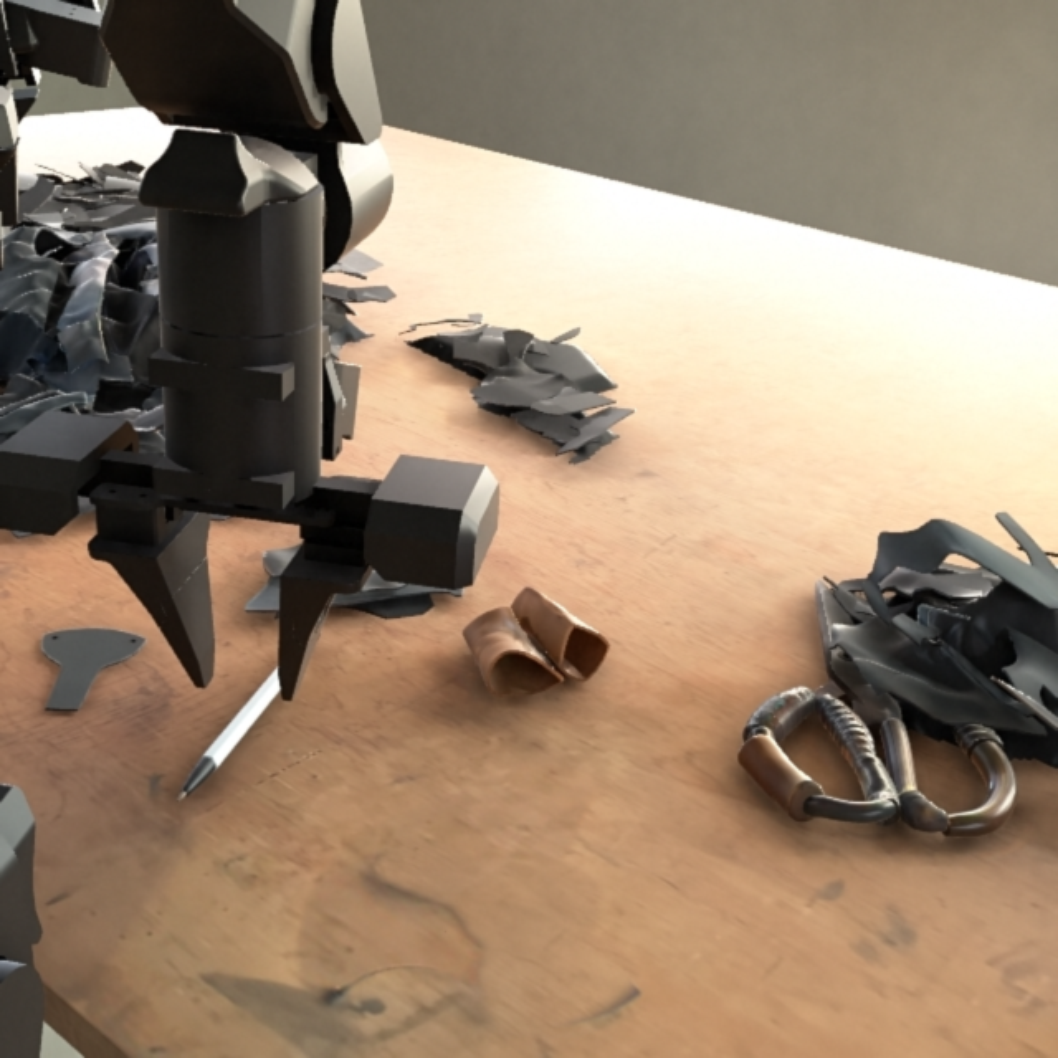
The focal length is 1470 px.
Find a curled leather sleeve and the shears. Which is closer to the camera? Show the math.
Curled leather sleeve: at (572, 647), depth ≈ 71.6 cm
Shears: at (898, 791), depth ≈ 61.7 cm
Compare the depths: 61.7 < 71.6
Closer: shears
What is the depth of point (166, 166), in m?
0.466
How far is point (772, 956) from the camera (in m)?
0.534
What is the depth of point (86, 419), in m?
0.572
